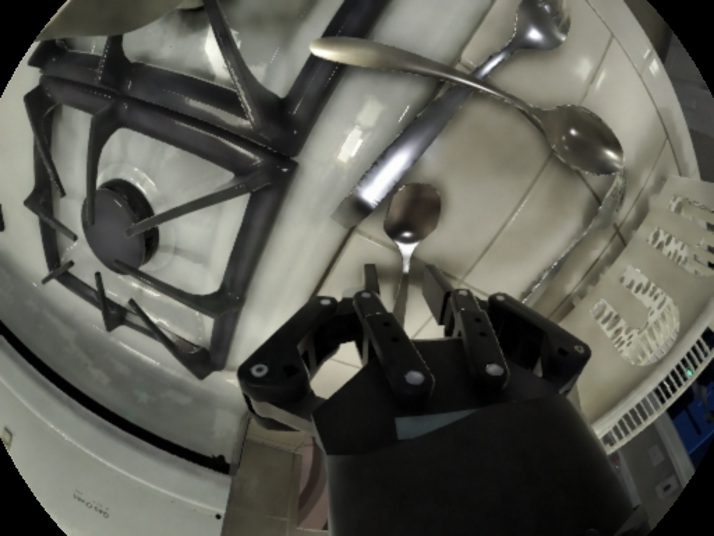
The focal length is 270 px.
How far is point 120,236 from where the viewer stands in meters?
0.156

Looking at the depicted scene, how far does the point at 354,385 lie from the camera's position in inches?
3.09

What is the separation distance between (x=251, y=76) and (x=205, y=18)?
0.281ft

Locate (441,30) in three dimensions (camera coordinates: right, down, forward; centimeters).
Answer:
(4.3, -12.2, 9.7)

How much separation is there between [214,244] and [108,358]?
0.220m

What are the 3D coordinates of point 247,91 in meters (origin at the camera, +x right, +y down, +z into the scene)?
(-0.048, -0.077, 0.095)

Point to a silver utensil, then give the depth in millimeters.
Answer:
[615, 194], 124 millimeters

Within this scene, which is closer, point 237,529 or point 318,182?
point 318,182

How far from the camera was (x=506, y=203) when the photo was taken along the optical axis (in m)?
0.145

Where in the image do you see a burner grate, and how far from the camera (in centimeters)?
(283, 115), 12.0 centimeters

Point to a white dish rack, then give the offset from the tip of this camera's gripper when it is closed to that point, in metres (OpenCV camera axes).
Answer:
[607, 367], offset (0.154, 0.066, -0.043)

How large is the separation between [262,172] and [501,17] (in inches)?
6.16

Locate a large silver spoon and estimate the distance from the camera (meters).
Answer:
(600, 157), 0.112 meters

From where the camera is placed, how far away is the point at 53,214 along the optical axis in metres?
0.150

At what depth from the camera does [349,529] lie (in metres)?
0.032

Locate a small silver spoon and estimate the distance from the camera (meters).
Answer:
[413, 226], 0.152 meters

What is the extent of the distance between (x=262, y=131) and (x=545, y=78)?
158 mm

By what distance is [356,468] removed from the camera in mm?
44

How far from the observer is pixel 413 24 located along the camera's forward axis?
0.098m

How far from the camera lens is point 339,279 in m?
0.172

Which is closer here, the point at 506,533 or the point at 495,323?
the point at 506,533

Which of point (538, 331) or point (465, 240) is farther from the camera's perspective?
point (465, 240)
